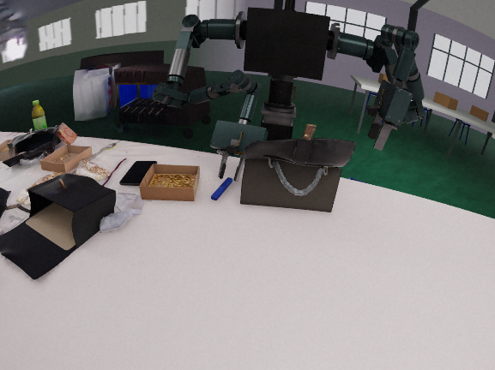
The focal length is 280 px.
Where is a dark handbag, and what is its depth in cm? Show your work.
Position in the image: (270, 171)
Opposite edges: (244, 161), (342, 170)
Size in pixels = sqrt((342 - 244)^2 + (170 - 161)^2) = 98 px
Real size ≈ 23.7 cm
Distance from the camera = focal length * real size / size in pixels = 280 * 23.7 / 98 = 67.7 cm
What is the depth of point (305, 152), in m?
0.529
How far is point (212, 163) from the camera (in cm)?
90.3
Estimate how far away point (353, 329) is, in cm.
43.5
